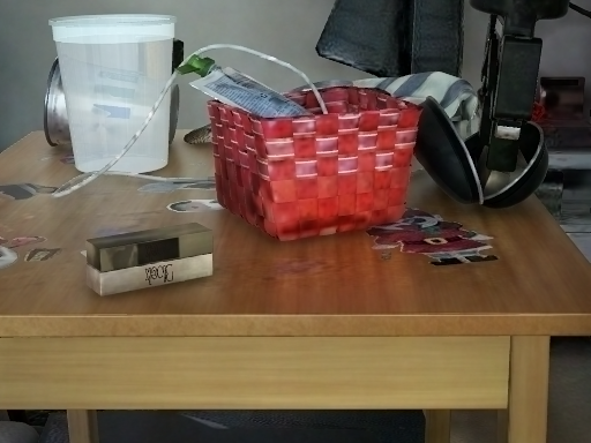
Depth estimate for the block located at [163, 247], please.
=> 25.3 inches
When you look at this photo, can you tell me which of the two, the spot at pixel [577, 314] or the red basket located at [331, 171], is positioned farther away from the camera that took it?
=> The red basket located at [331, 171]
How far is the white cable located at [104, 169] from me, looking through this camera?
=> 32.0 inches
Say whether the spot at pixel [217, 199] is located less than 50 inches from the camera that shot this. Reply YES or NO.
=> YES
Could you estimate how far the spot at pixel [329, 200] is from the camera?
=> 29.3 inches
